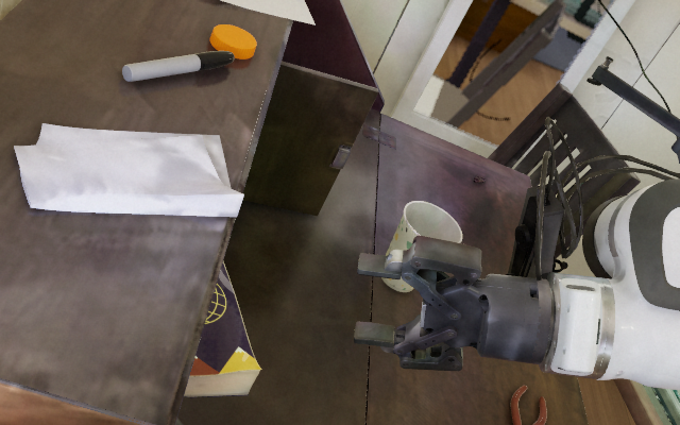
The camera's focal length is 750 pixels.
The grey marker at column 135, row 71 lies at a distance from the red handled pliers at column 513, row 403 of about 62.6 cm.
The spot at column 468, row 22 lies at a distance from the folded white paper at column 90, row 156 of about 133.1 cm.
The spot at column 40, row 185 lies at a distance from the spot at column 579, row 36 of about 150.7 cm.
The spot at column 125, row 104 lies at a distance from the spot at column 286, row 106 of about 30.6 cm.
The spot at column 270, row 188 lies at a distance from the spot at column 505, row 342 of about 51.4 cm.
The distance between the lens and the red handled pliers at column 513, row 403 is 97.8 cm.
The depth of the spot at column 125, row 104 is 70.4 cm.
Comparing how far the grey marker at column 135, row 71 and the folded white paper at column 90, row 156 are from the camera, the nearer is the folded white paper.
